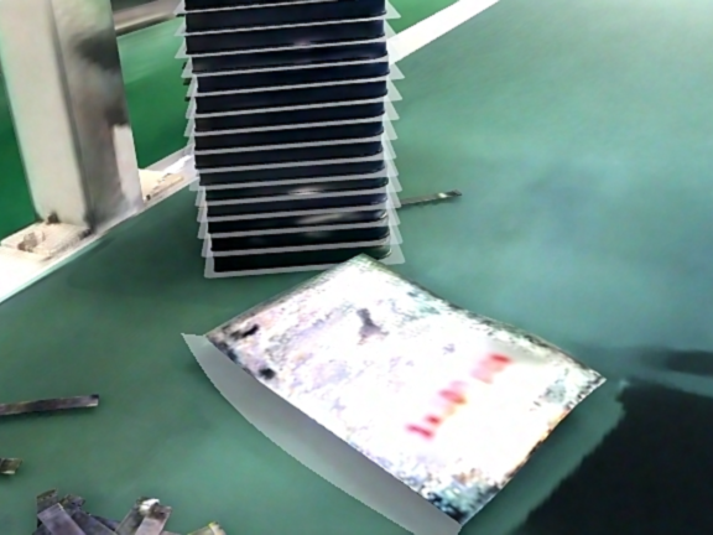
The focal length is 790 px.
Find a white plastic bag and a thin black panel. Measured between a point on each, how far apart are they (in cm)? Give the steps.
White plastic bag: at (475, 415), depth ≈ 26.0 cm
Thin black panel: at (298, 237), depth ≈ 39.2 cm
Offset across the image ≈ 8.1 cm
Depth offset = 39.2 - 26.0 = 13.2 cm
Straight-line distance = √(offset across the image² + depth offset²) = √(8.1² + 13.2²) = 15.5 cm
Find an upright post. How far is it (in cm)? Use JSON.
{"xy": [82, 177], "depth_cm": 44.1}
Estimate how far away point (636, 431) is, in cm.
26.4
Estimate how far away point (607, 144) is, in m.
0.516
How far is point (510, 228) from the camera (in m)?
0.414
